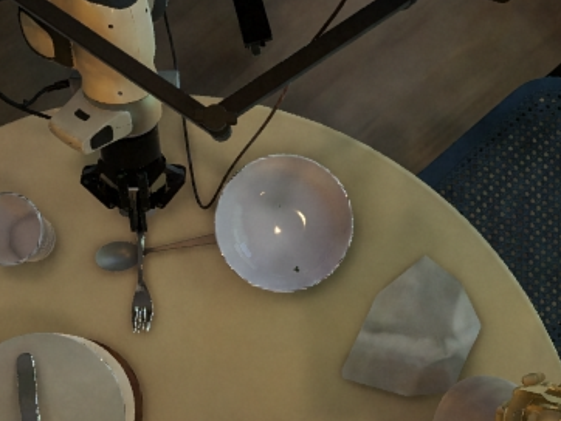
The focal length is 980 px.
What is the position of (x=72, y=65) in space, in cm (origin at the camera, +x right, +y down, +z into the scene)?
(-23.5, -16.3, 111.8)

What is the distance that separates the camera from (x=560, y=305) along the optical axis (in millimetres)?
1595

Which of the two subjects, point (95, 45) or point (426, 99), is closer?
point (95, 45)

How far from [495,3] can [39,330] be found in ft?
4.280

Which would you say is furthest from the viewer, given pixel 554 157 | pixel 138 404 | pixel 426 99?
pixel 426 99

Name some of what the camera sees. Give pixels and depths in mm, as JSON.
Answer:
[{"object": "flat angular sheet", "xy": [413, 352], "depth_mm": 1257}, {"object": "silver fork", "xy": [143, 299], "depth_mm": 1296}]

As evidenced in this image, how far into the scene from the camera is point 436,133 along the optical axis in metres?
2.107

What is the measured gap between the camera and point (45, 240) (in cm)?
124.5

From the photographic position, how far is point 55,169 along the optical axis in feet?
4.355

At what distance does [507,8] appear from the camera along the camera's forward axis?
7.021 feet

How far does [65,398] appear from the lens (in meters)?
1.163

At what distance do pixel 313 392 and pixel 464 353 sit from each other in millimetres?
202

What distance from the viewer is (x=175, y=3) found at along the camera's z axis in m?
2.156

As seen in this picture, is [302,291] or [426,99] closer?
[302,291]

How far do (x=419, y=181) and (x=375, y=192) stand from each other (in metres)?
0.060

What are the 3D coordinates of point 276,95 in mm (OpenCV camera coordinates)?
(-8, -250, 2125)

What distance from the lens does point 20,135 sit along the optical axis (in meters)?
1.335

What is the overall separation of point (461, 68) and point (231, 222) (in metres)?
1.006
